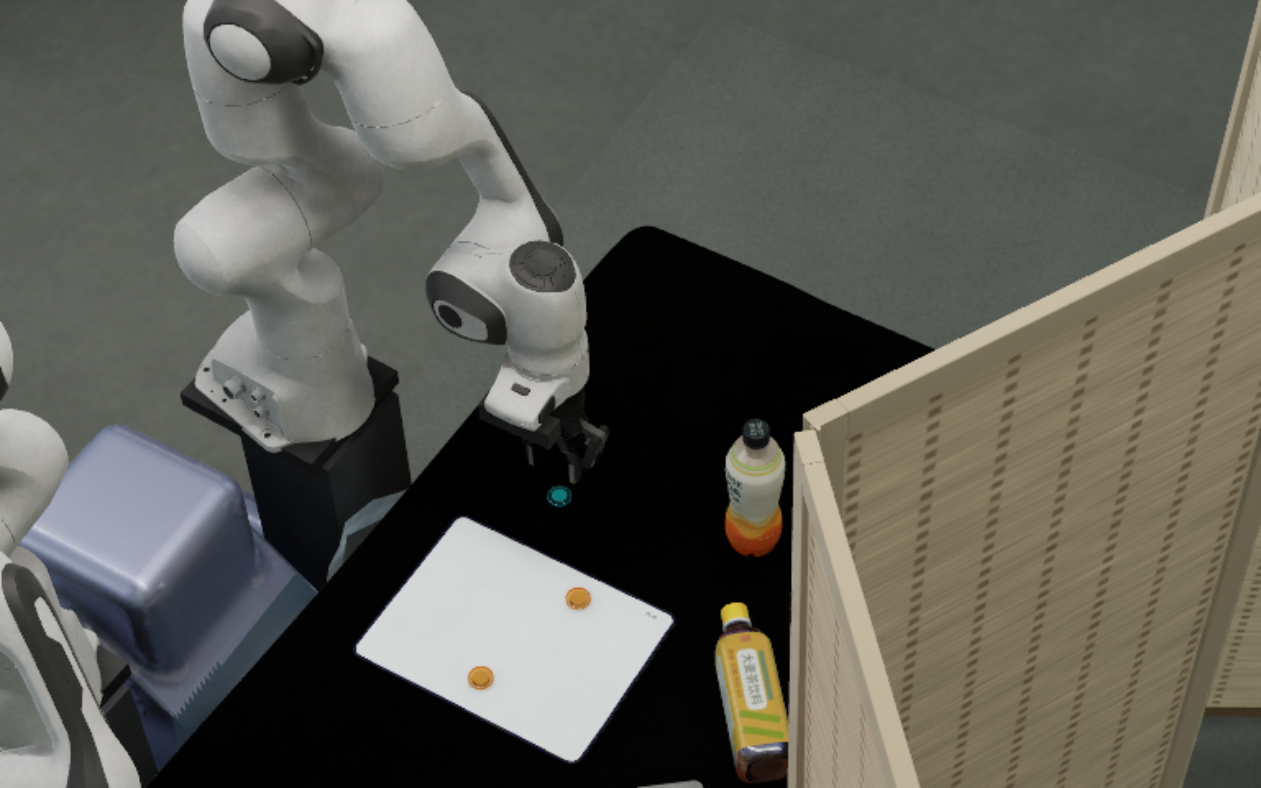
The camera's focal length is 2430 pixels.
The real width of the whiteboard at (491, 613) is roughly 0.3 metres.
The camera is separated from the yellow capped drink bottle at (767, 723) by 2.6 metres.
